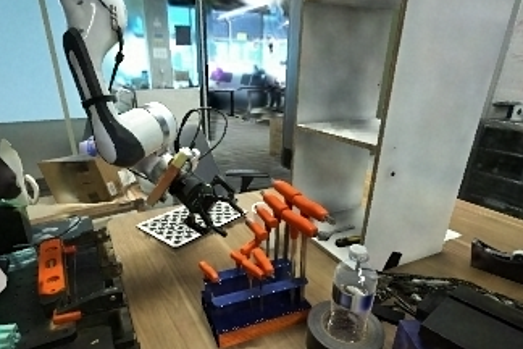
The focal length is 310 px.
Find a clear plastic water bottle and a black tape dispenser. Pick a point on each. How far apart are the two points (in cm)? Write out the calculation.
Clear plastic water bottle: pixel (362, 280), depth ~ 46.1 cm
Black tape dispenser: pixel (520, 260), depth ~ 70.6 cm
Difference in the image plane ~ 45.5 cm
Depth difference = 70.6 - 46.1 = 24.5 cm
Distance = sqrt(difference in the image plane**2 + depth difference**2) = sqrt(45.5**2 + 24.5**2) = 51.7 cm
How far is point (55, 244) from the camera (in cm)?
61.8
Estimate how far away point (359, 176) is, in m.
1.03
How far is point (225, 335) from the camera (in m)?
0.54
